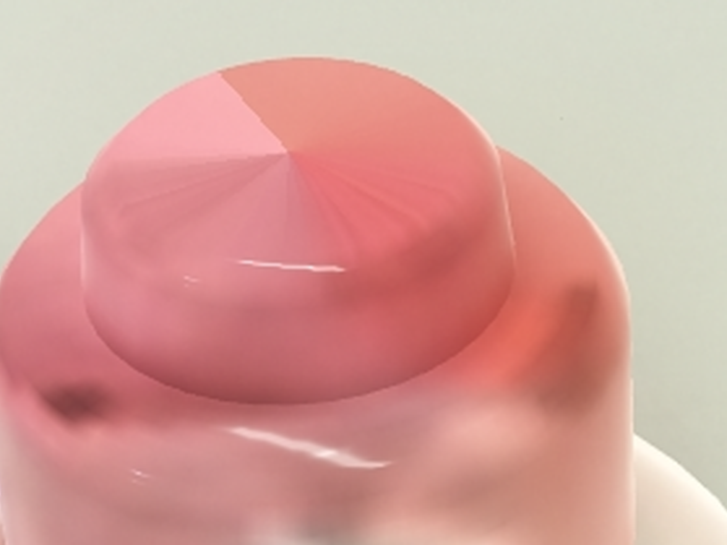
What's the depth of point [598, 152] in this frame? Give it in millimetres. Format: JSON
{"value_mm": 479}

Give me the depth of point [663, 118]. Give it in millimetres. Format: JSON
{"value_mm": 487}

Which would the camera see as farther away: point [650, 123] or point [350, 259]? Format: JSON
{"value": "point [650, 123]"}

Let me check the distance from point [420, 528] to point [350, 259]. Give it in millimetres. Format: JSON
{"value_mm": 22}

